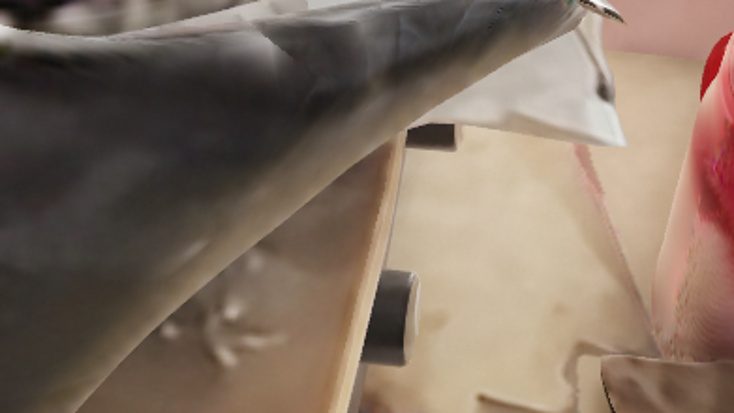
### Could you work out the distance between pixel (57, 177) and pixel (252, 15)? Give it in centimeters. Leave out the unit.
17.8

### Calculate the distance from pixel (487, 17) to pixel (87, 288). Give it in centimeters. Leave out the unit.
3.9

### Now find how far pixel (77, 164) is from pixel (385, 291). Give it in centimeters. Leave out the unit.
23.3

### Report the depth value at pixel (87, 288). Give it in centimeters. Leave out the unit.
12.2

### At what distance from the camera does pixel (77, 164) appear? Give it in centimeters. Leave out the unit.
10.7

### Judging by depth only, is pixel (57, 177) nearer to the viewer than pixel (252, 15)?
yes

### What's the distance from my viewpoint to pixel (113, 321)? Give it in centimeters. Leave out the unit.
13.1

### Which one is more distant from the lens: pixel (487, 17) or pixel (385, 291)?
pixel (385, 291)

